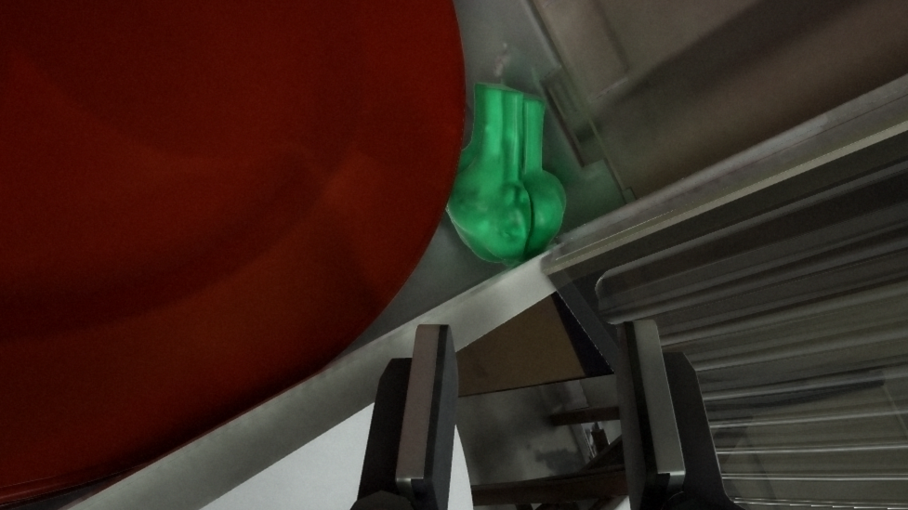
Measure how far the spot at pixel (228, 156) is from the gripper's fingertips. The fingertips are 119 mm from the spot at pixel (228, 156).
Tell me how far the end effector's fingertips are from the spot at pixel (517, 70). The gap is 136 mm.
